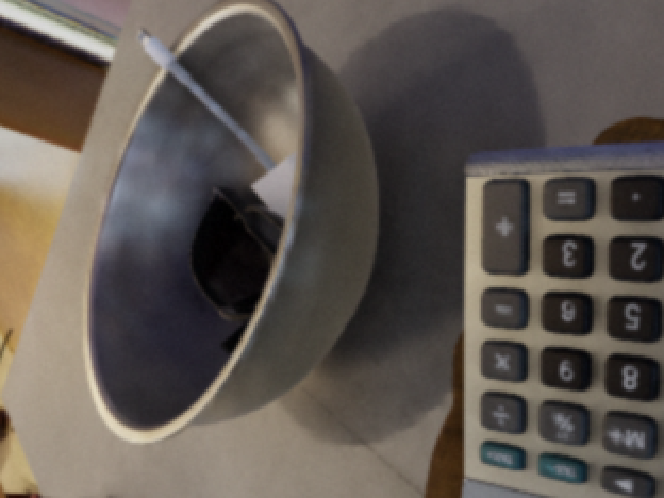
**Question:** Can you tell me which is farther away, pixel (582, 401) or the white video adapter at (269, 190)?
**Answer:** white video adapter at (269, 190)

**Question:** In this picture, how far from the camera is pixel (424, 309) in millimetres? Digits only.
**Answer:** 314

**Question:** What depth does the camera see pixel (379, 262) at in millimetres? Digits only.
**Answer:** 348

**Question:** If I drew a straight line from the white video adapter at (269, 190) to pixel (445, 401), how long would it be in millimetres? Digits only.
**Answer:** 160

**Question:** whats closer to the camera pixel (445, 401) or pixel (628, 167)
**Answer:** pixel (628, 167)

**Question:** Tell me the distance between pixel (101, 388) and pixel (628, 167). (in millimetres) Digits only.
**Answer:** 280

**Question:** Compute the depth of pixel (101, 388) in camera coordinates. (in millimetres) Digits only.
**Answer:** 372

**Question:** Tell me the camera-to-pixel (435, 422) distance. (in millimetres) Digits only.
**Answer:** 292

